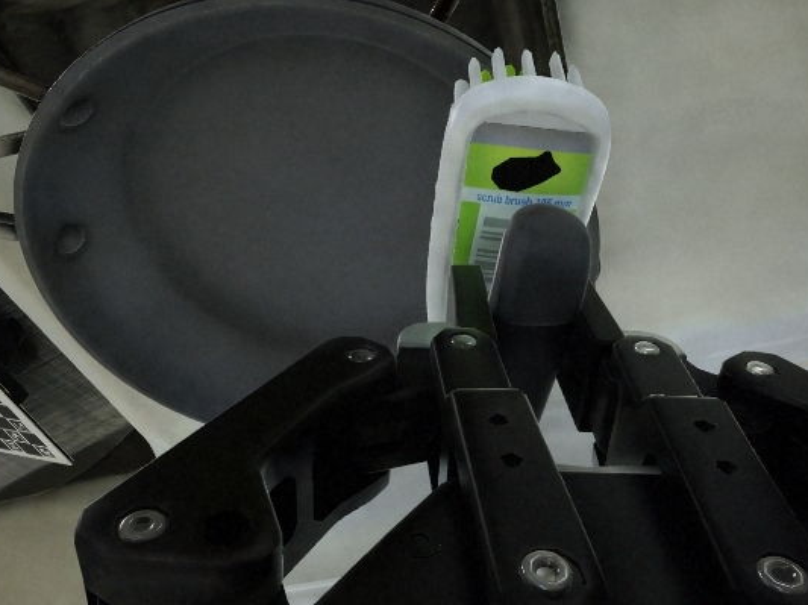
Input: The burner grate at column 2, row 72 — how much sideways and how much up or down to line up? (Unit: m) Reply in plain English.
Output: Needs 0.170 m to the left and 0.041 m up to point at the burner grate at column 2, row 72.
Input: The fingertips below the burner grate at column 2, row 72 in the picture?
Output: Yes.
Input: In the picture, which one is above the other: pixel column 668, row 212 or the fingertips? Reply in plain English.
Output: In the picture, pixel column 668, row 212 is above the fingertips.
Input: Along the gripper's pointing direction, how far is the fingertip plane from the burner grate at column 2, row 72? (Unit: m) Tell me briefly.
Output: Estimated 0.114 m.
